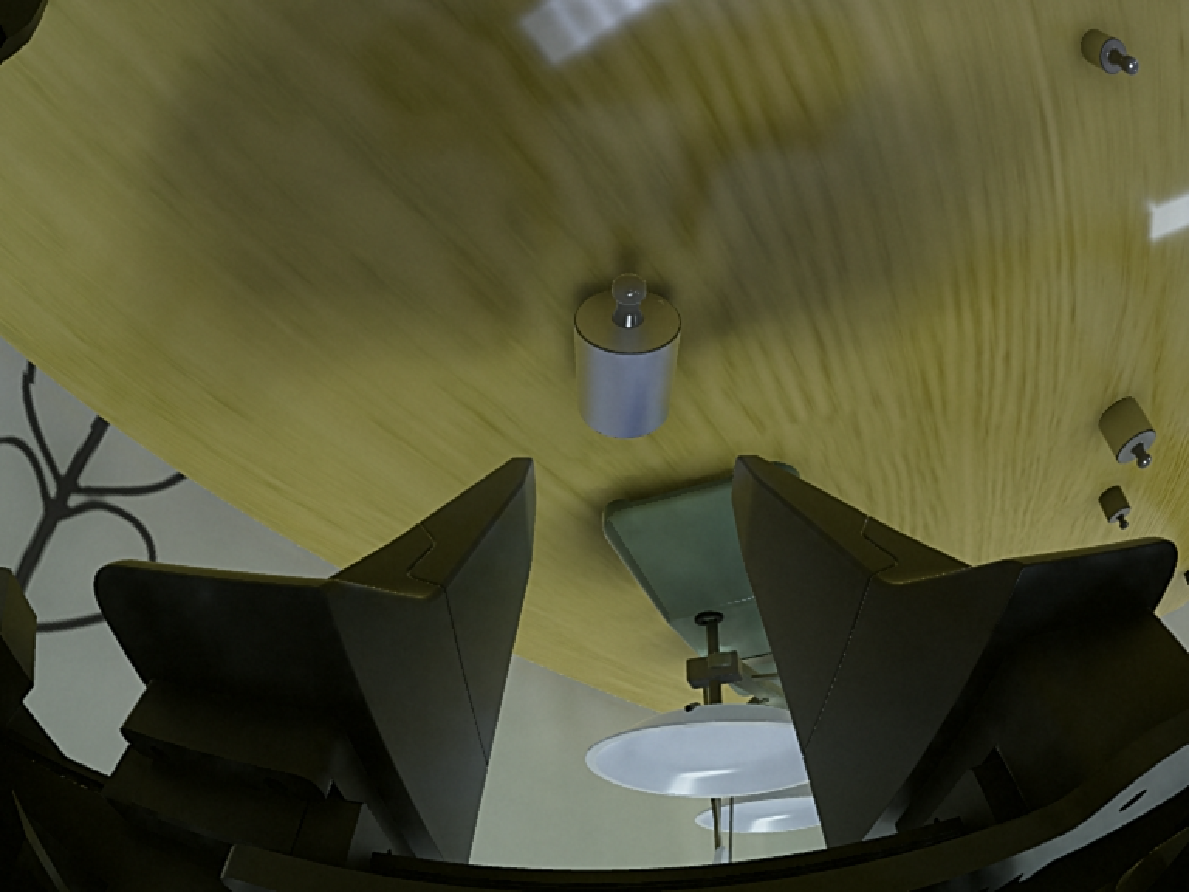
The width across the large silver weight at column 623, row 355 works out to twenty-two millimetres.
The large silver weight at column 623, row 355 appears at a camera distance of one hundred fifteen millimetres.
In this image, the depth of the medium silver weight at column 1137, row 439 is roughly one hundred forty-five millimetres.
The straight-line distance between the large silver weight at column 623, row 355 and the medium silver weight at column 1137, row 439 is one hundred ninety-six millimetres.
